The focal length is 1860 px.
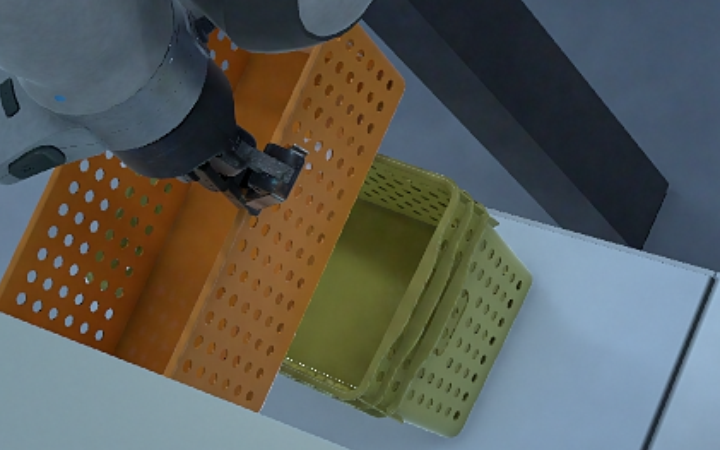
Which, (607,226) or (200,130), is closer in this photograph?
(200,130)

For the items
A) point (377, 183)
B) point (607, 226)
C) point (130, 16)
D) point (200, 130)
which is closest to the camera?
point (130, 16)

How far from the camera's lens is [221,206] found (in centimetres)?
128.6

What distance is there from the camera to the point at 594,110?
7.644 feet

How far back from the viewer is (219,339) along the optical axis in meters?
1.146

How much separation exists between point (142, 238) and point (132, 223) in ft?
0.417

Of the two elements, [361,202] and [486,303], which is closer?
[486,303]

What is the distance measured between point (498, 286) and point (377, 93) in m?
0.198

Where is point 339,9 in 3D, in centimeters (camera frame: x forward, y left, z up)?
(84.2, 0.9, 9.8)

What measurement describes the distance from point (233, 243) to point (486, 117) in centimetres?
114.0

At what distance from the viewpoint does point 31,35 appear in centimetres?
84.9

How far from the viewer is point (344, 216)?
4.011 ft

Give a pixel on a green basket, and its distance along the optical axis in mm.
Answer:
(484, 367), 1357 mm

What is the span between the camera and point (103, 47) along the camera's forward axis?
2.880ft

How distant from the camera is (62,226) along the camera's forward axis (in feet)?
4.035

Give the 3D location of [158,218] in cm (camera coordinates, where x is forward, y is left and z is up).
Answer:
(129.0, 14.0, 0.5)

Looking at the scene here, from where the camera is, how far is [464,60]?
6.819 ft

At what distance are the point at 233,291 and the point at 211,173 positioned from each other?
4.69 inches
